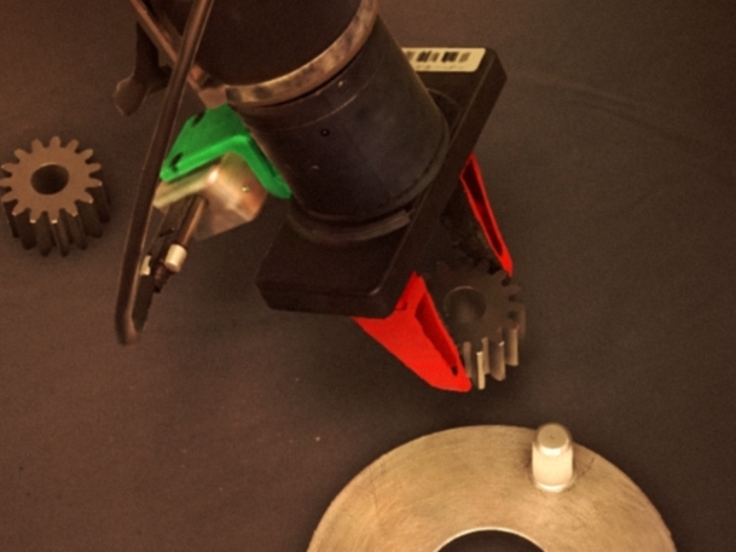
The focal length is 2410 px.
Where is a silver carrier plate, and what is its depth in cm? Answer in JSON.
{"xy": [580, 511], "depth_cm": 87.8}
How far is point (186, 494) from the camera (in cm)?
90.6
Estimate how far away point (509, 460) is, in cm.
89.2
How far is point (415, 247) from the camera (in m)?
0.792
